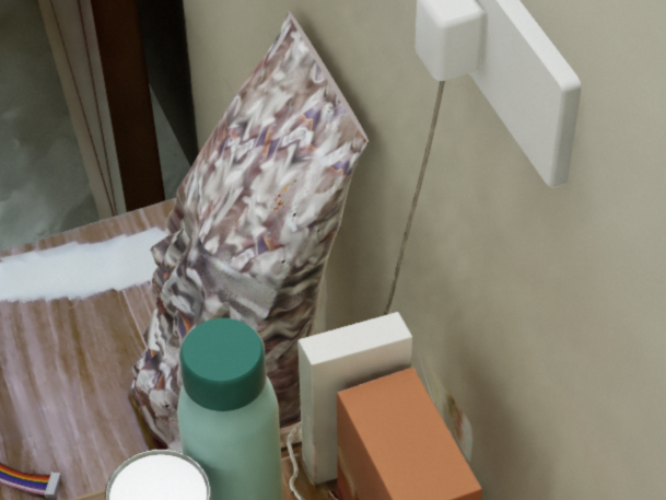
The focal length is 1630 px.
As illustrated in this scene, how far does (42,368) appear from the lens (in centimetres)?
135.7

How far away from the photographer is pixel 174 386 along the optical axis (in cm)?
119.6

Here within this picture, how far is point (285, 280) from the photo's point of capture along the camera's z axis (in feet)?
3.684

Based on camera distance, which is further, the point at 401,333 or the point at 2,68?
the point at 2,68

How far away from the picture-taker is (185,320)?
3.812 ft

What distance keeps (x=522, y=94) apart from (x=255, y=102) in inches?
14.71

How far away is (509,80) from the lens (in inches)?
31.78

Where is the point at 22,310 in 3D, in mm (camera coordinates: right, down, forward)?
(-269, 52, 1398)

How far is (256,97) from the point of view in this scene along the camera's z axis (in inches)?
44.93

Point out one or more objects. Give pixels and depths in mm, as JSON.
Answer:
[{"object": "multicolored wire connector", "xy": [23, 483], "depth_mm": 1278}]

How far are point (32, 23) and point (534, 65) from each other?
193.9 centimetres

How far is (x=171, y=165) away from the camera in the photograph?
94.16 inches

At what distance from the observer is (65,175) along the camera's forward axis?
2.381 m

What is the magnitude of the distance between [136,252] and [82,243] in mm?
50

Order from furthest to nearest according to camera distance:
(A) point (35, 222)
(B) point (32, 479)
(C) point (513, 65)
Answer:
1. (A) point (35, 222)
2. (B) point (32, 479)
3. (C) point (513, 65)

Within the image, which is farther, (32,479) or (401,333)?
(32,479)

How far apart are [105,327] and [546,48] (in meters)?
0.703

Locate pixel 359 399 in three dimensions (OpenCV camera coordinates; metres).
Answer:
(0.015, 0.088, 0.966)
